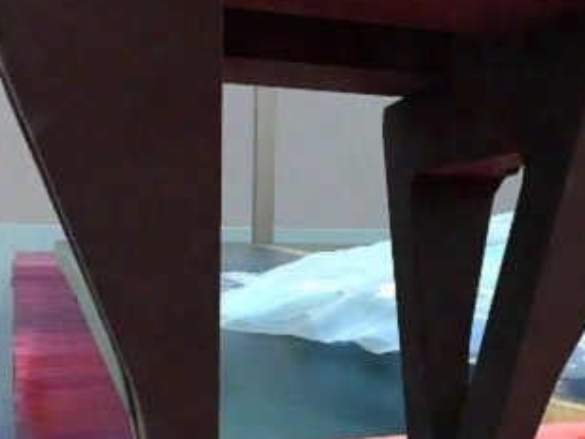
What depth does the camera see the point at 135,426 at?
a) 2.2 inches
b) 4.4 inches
b)
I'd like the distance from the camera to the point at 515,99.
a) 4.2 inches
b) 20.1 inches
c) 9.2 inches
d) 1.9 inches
a)
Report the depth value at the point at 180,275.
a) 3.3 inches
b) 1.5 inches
a)
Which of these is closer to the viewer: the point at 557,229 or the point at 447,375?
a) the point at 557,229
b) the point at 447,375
a)
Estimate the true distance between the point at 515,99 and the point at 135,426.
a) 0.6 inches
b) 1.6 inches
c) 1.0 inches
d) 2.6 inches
d)
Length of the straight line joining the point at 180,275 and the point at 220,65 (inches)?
0.8 inches
